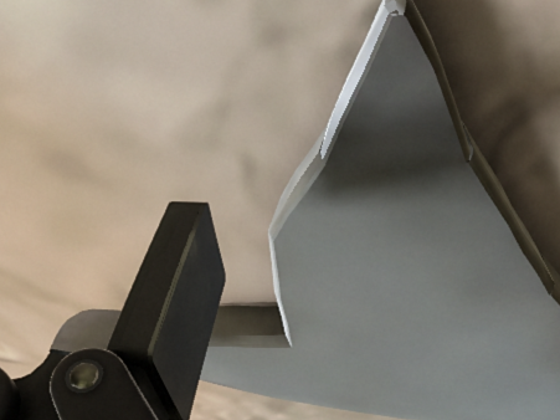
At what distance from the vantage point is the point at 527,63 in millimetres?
120

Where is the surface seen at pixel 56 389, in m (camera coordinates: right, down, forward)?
(-0.032, 0.026, 0.075)

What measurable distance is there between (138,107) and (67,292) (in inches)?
3.91

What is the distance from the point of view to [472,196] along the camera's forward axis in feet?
0.418

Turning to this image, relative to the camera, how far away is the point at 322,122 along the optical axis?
5.52 inches

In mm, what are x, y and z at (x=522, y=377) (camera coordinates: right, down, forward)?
(82, 61, 180)

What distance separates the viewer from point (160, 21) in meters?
0.128

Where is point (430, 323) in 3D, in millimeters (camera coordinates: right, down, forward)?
(44, 35, 163)

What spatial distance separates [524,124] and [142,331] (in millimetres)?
103

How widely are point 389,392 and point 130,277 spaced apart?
3.89 inches

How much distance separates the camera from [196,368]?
0.103 m

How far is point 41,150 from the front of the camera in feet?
0.533

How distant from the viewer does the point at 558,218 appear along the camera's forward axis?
0.151 meters

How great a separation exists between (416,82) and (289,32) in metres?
0.033

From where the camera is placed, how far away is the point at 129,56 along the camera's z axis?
0.135 m

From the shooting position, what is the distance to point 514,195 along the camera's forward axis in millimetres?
148
